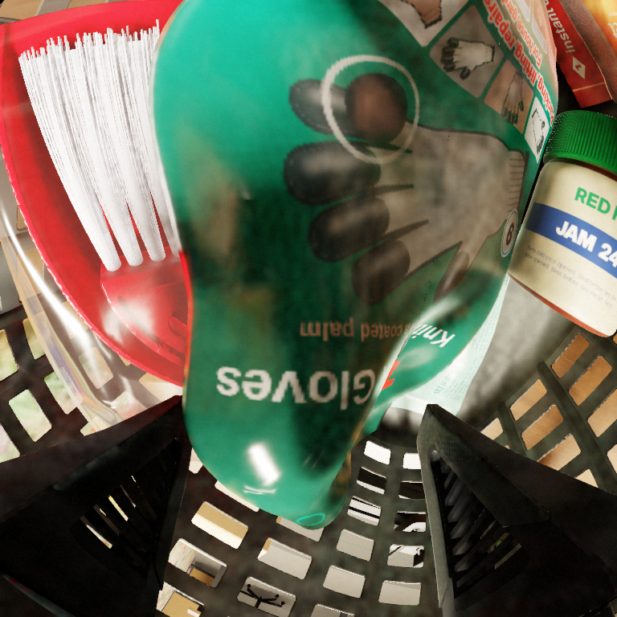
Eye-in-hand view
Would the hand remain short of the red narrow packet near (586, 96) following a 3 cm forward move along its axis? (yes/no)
yes

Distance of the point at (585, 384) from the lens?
17.6 cm

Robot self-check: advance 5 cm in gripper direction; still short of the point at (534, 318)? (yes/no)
yes

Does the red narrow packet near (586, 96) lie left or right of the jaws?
right

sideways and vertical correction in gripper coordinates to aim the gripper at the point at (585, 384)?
right: 22.6 cm; down: 5.8 cm

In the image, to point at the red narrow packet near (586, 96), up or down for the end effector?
up

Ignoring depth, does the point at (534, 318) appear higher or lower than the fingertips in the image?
higher

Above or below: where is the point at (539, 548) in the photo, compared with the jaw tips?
below

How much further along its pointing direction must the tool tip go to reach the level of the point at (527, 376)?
5.8 cm

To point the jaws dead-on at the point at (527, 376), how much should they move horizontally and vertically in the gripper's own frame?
right: 13.1 cm; down: 2.9 cm

